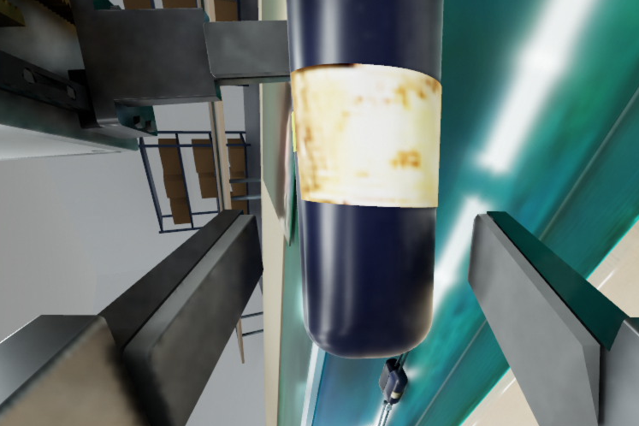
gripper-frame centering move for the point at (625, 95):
204 millimeters right and 18 millimeters up
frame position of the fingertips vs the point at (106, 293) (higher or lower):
higher
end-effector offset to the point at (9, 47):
87 millimeters left, 39 millimeters up and 30 millimeters forward
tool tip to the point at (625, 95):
309 millimeters
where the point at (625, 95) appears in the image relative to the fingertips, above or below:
above
